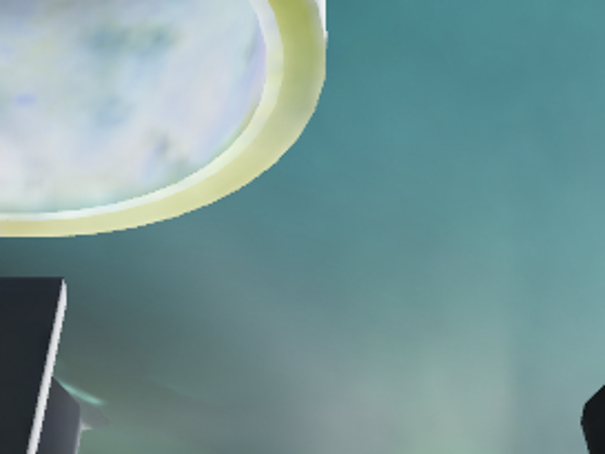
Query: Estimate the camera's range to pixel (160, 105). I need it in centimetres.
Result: Somewhere near 18.5 cm.
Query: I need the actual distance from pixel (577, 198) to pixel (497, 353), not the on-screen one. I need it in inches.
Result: I'd say 3.2 in.
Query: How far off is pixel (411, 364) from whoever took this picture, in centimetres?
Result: Somewhere near 33.9 cm.
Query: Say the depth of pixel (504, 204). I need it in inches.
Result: 10.4 in.
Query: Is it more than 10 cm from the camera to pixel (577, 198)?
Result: yep
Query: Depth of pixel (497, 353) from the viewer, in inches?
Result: About 13.1 in from the camera.
